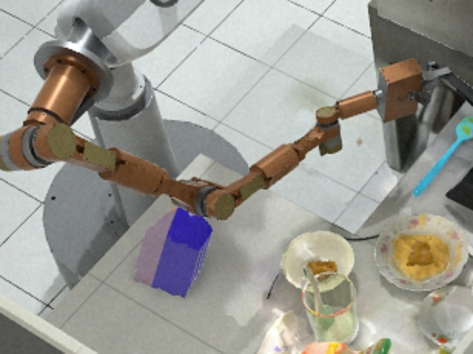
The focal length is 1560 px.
What's the length of the vector from the white floral plate at (381,256) to the yellow food at (404,247), in m?
0.06
I'm about to grab the white floral plate at (381,256). How wide is it, in m?
0.20
Give your best guess for how wide the yellow food at (404,247) is. Use m.
0.12
Work out how far the clear cup at (336,288) is from the camera's viewpoint. Use m.
3.29
